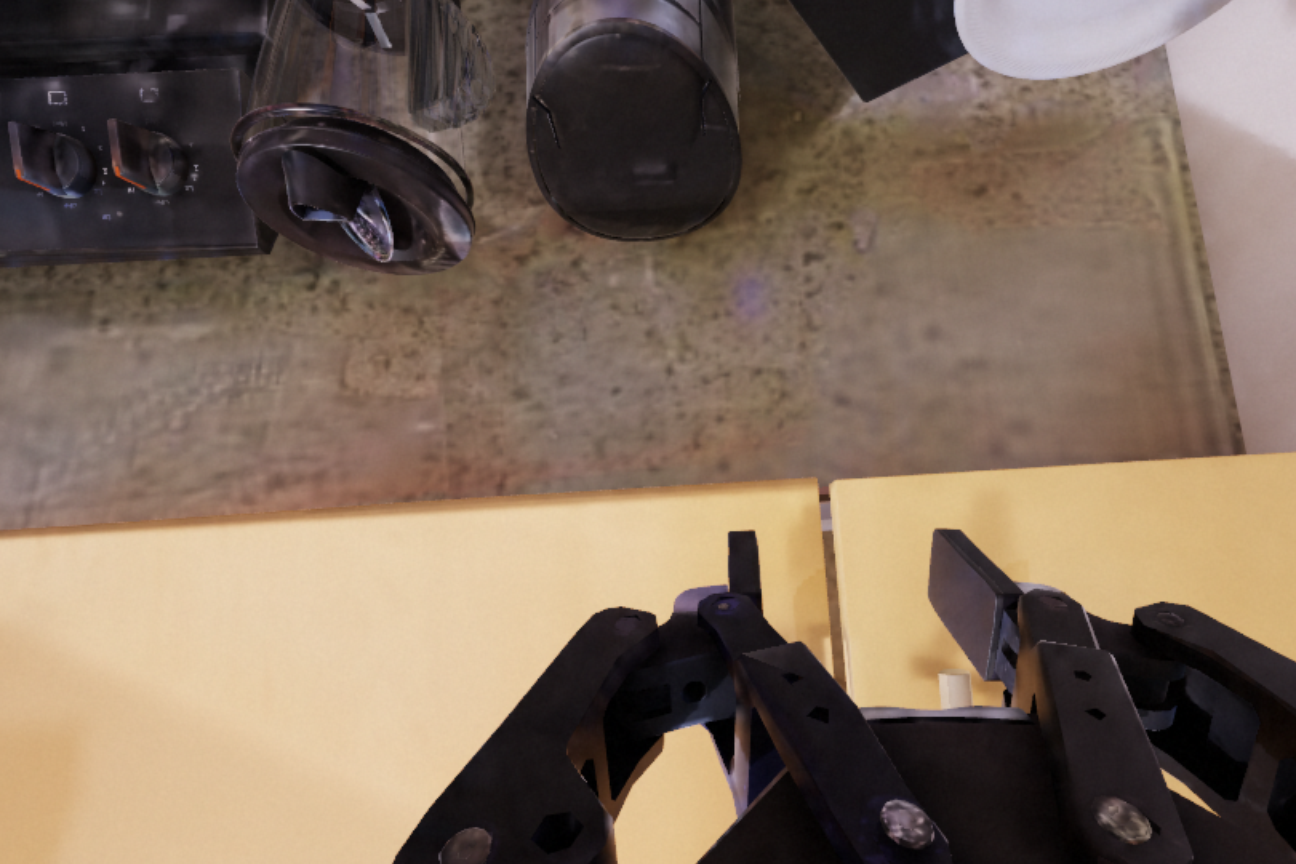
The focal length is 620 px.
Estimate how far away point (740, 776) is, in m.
0.103
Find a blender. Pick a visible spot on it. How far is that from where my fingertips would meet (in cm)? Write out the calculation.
Where the fingertips would meet: at (842, 562), depth ≈ 17.0 cm
Blender: at (332, 24), depth ≈ 41.5 cm
Forward = object depth − fingertip depth = 41.5 − 17.0 = 24.5 cm
Right of the fingertips ≈ -30.0 cm
Down from the fingertips ≈ -31.4 cm
Straight-line distance = √(forward² + right² + down²) = √(24.5² + (-30.0)² + (-31.4)²) = 49.9 cm
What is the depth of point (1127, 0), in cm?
47.2
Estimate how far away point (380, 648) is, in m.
0.275
